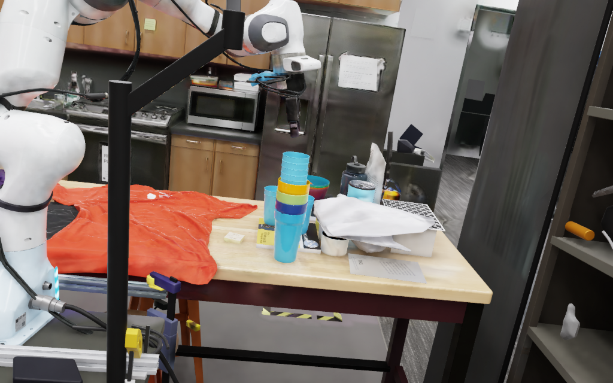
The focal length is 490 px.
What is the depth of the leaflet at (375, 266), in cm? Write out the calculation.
Physical span ≈ 21.5 cm
Opposite edges: (349, 263), (422, 272)
Span in pixels = √((422 − 349)² + (272 − 263)²) = 74 px
Depth = focal length × physical span ÷ span in pixels = 490 × 21.5 ÷ 74 = 142.4 cm
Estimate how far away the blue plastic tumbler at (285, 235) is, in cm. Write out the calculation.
Physical span ≈ 7.1 cm
Opposite edges: (274, 234), (300, 237)
Span in pixels = √((300 − 274)² + (237 − 234)²) = 26 px
Depth = focal length × physical span ÷ span in pixels = 490 × 7.1 ÷ 26 = 133.8 cm
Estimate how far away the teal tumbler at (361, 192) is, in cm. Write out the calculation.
Physical span ≈ 8.6 cm
Opposite edges: (347, 190), (374, 195)
Span in pixels = √((374 − 347)² + (195 − 190)²) = 27 px
Depth = focal length × physical span ÷ span in pixels = 490 × 8.6 ÷ 27 = 156.1 cm
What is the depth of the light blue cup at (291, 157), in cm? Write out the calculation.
Physical span ≈ 7.0 cm
Opposite edges: (282, 156), (308, 159)
Span in pixels = √((308 − 282)² + (159 − 156)²) = 26 px
Depth = focal length × physical span ÷ span in pixels = 490 × 7.0 ÷ 26 = 131.9 cm
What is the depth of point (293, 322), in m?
2.96
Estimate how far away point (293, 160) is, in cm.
127.1
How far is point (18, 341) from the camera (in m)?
0.85
